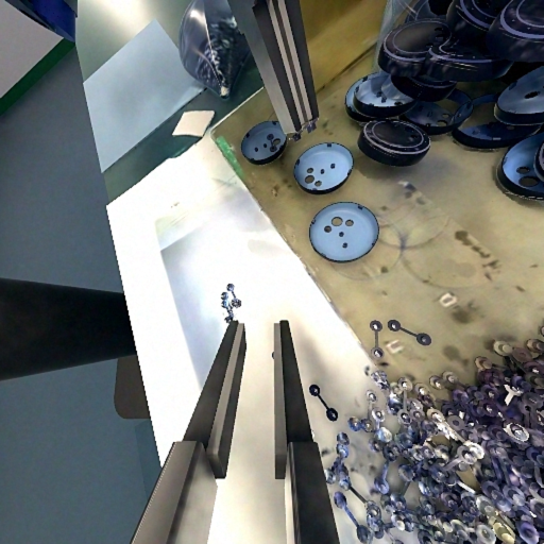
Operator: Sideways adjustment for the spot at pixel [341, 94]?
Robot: Right 3.9in.
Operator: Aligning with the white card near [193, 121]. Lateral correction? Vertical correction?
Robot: Left 5.3in; up 7.0in.
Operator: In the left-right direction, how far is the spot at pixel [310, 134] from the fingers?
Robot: Right 2.3in.
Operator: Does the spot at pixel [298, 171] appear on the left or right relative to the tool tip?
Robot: Right.
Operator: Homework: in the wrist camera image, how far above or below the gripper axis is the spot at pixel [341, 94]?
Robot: Up 7.2in.
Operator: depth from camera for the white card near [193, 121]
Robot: About 12.6in.
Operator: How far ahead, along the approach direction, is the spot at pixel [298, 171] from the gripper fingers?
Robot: About 7.2in.
